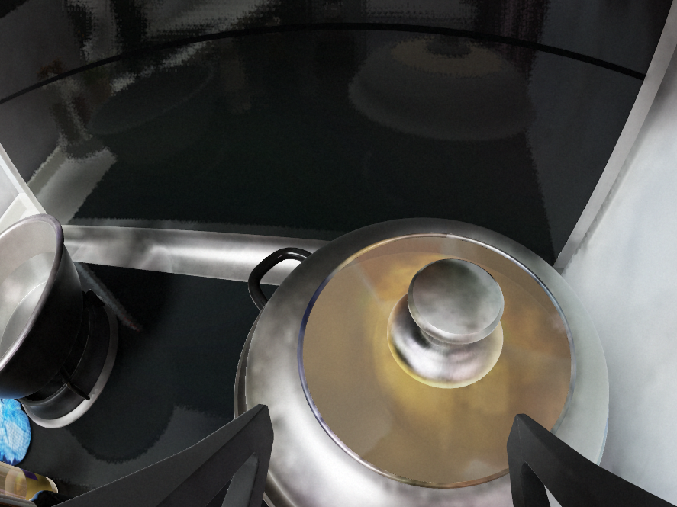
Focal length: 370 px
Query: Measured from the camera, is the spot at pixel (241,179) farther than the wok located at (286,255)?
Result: Yes
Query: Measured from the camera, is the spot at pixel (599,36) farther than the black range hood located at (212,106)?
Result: No
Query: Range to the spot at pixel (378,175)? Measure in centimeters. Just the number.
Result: 38.2
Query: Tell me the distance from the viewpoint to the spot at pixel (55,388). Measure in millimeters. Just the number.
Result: 402
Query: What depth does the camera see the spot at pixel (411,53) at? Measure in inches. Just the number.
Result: 10.7
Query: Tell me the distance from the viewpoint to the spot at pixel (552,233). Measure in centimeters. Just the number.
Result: 38.3
